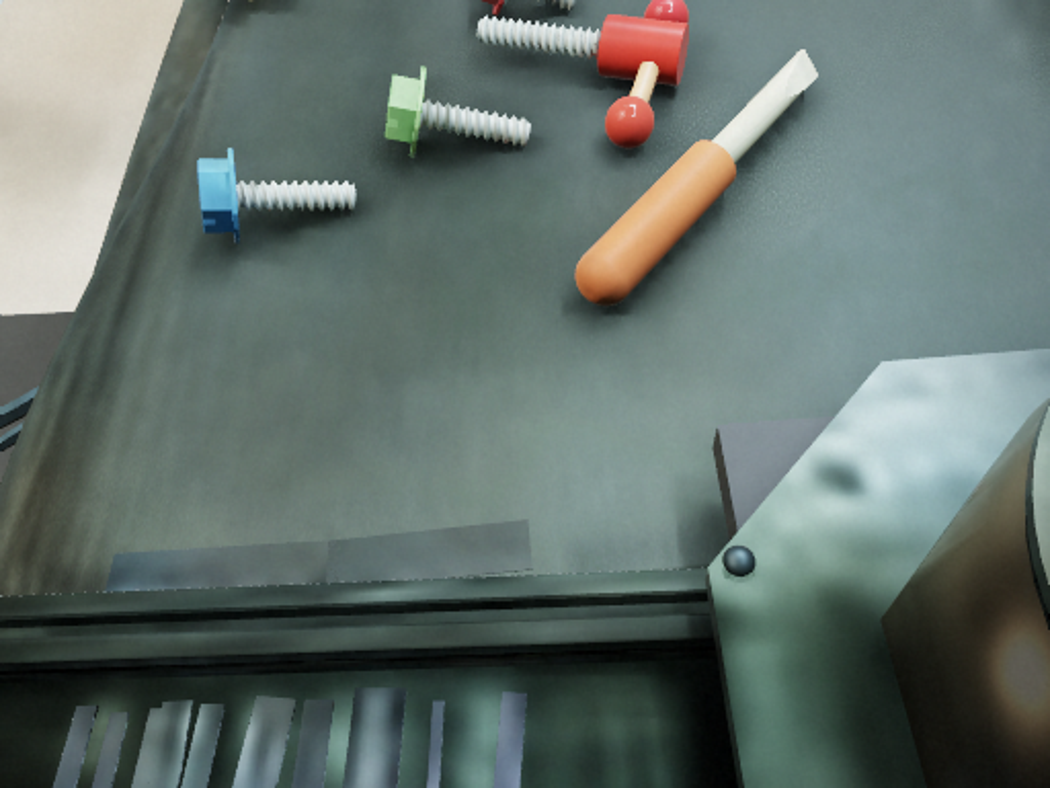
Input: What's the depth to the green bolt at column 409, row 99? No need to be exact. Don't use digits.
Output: thirteen inches
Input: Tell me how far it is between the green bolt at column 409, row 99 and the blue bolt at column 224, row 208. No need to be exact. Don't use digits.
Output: three inches
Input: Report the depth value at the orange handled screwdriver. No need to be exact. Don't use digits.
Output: twelve inches
